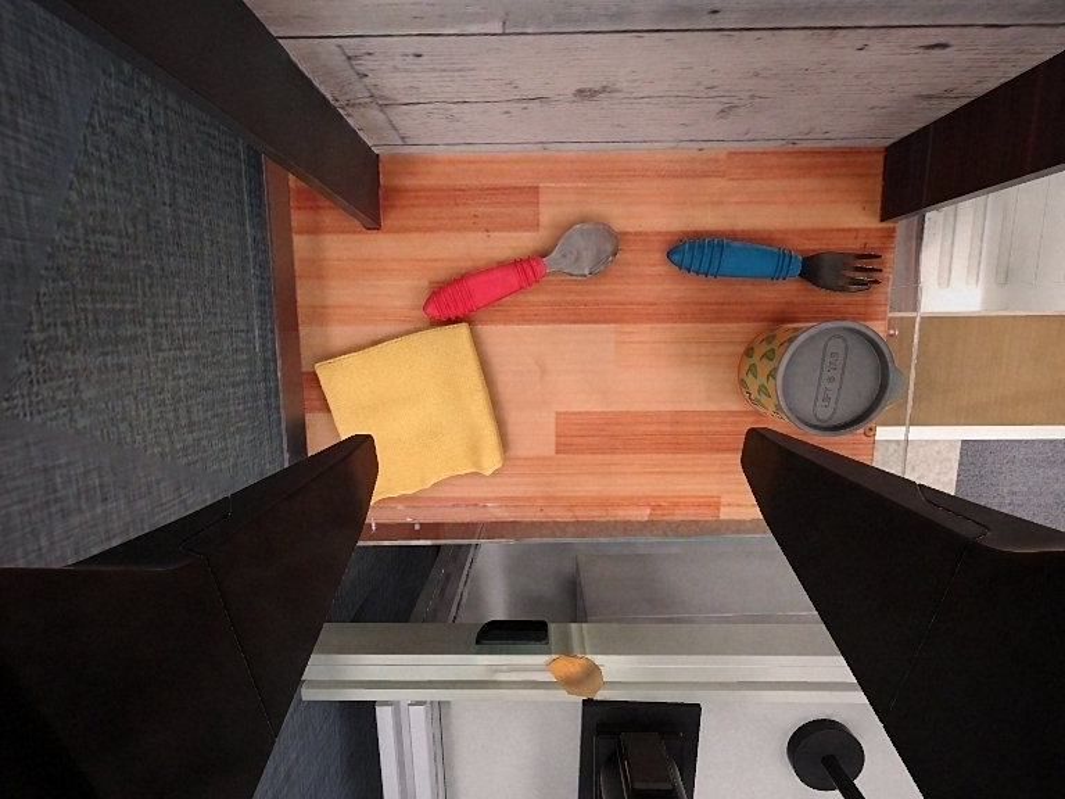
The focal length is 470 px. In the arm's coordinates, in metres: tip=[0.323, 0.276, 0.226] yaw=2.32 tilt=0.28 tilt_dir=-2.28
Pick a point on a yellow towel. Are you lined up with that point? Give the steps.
Yellow towel: pixel (434, 372)
Where the gripper would land: (547, 372)
Error right in the image ≈ -0.075 m
Error up in the image ≈ 0.002 m
Image right, in the arm's axes = (cos(yaw), sin(yaw)) = (cos(2.32), sin(2.32)) = (-0.681, 0.732)
Image up, in the arm's axes = (-sin(yaw), cos(yaw)) = (-0.732, -0.681)
Move = error right × image right + error up × image up = -0.075 × (-0.681, 0.732) + 0.002 × (-0.732, -0.681) = (0.050, -0.056) m
New position = tip + move = (0.323, 0.276) + (0.050, -0.056) = (0.373, 0.220) m
Length of the move = √(0.050² + (-0.056)²) = 0.075 m
Lined up (within 0.02 m)? 0.075 ≥ 0.02, so no
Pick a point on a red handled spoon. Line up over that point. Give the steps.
Red handled spoon: pixel (487, 286)
Where the gripper would land: (547, 372)
Error right in the image ≈ -0.039 m
Error up in the image ≈ 0.057 m
Image right, in the arm's axes = (cos(yaw), sin(yaw)) = (cos(2.32), sin(2.32)) = (-0.681, 0.732)
Image up, in the arm's axes = (-sin(yaw), cos(yaw)) = (-0.732, -0.681)
Move = error right × image right + error up × image up = -0.039 × (-0.681, 0.732) + 0.057 × (-0.732, -0.681) = (-0.015, -0.067) m
New position = tip + move = (0.323, 0.276) + (-0.015, -0.067) = (0.308, 0.209) m
Length of the move = √((-0.015)² + (-0.067)²) = 0.069 m
Lined up before the move (within 0.02 m)? 0.069 ≥ 0.02, so no
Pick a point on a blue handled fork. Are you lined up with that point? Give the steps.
Blue handled fork: pixel (745, 257)
Where the gripper would land: (547, 372)
Error right in the image ≈ 0.125 m
Error up in the image ≈ 0.072 m
Image right, in the arm's axes = (cos(yaw), sin(yaw)) = (cos(2.32), sin(2.32)) = (-0.681, 0.732)
Image up, in the arm's axes = (-sin(yaw), cos(yaw)) = (-0.732, -0.681)
Move = error right × image right + error up × image up = 0.125 × (-0.681, 0.732) + 0.072 × (-0.732, -0.681) = (-0.138, 0.042) m
New position = tip + move = (0.323, 0.276) + (-0.138, 0.042) = (0.185, 0.318) m
Length of the move = √((-0.138)² + 0.042²) = 0.144 m
Lined up (within 0.02 m)? 0.144 ≥ 0.02, so no
